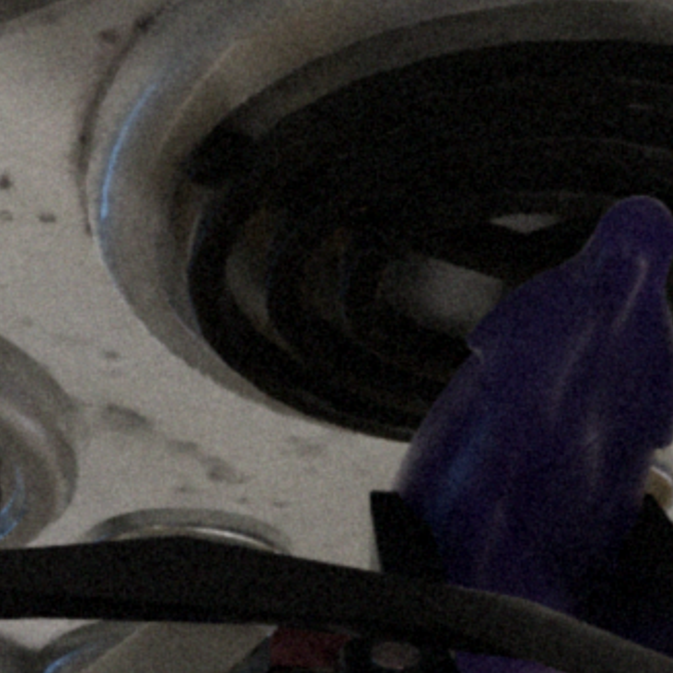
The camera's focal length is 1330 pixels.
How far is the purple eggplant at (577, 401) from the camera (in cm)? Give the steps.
Real size ≈ 2.3 cm
Opposite edges: (469, 357), (672, 441)
Apparent size = √((672 - 469)² + (441 - 357)²) = 220 px
Depth = focal length · real size / apparent size = 1330 · 2.3 / 220 = 13.9 cm
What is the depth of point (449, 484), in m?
0.147
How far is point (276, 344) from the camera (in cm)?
23.4
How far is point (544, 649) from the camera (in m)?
0.056
